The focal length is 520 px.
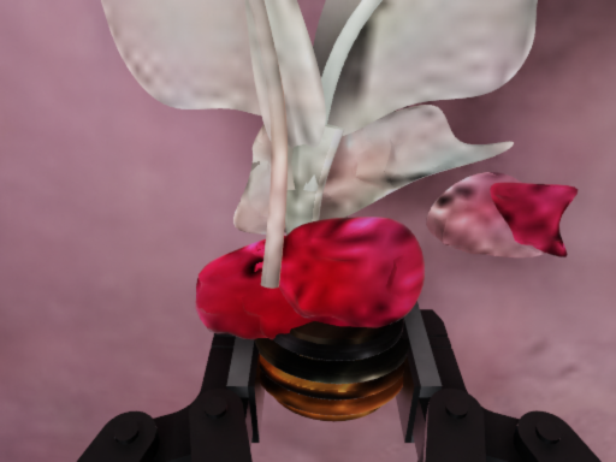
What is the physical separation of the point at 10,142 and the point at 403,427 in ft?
0.580

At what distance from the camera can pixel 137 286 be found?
225 millimetres

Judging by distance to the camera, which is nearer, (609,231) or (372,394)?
(372,394)

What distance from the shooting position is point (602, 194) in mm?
204

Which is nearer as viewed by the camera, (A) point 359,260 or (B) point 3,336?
(A) point 359,260

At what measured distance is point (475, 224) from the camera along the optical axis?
14.1 cm

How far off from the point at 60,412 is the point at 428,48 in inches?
9.52

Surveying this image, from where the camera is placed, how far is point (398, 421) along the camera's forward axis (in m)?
0.253

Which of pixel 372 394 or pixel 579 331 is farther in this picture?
pixel 579 331

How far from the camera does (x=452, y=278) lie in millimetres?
220

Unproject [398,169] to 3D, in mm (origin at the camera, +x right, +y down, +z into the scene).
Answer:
(21, -15, 121)

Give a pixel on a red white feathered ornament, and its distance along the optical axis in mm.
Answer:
[337, 291], 119 mm

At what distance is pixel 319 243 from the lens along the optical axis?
0.114m

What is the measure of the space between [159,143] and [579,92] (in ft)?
0.515

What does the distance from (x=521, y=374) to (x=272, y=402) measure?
11.8cm

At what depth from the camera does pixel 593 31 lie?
18.0cm

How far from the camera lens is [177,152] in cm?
20.0

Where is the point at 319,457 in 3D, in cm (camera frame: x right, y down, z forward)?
(0.6, 11.5, 26.3)
